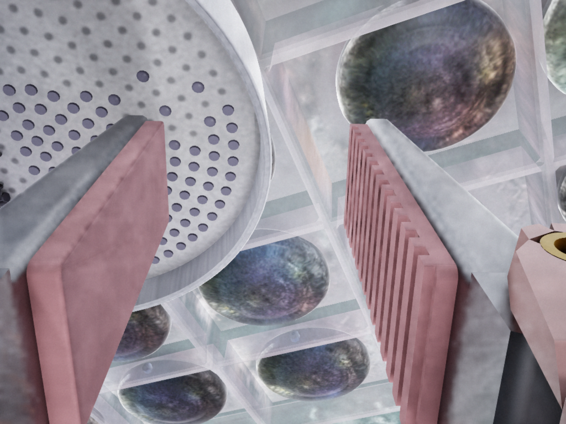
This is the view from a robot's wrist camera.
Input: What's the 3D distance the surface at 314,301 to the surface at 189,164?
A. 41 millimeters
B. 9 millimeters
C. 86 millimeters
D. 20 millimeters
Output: C
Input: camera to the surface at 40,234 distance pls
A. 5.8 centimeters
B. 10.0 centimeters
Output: A
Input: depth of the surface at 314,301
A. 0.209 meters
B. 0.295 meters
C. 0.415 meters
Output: A
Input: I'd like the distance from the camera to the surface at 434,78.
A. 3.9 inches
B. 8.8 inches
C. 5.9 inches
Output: C
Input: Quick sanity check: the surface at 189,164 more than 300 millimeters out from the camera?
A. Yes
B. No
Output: B
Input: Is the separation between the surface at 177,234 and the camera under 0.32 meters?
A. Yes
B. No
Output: A
